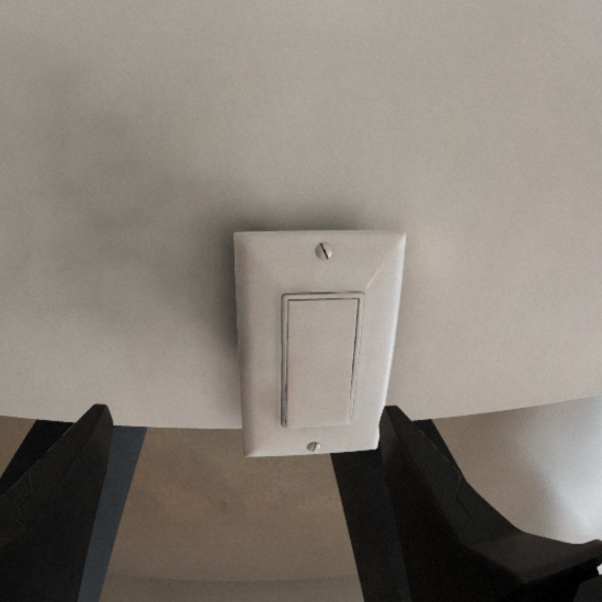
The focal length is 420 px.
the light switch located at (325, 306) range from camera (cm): 16.9
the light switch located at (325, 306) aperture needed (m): 0.070
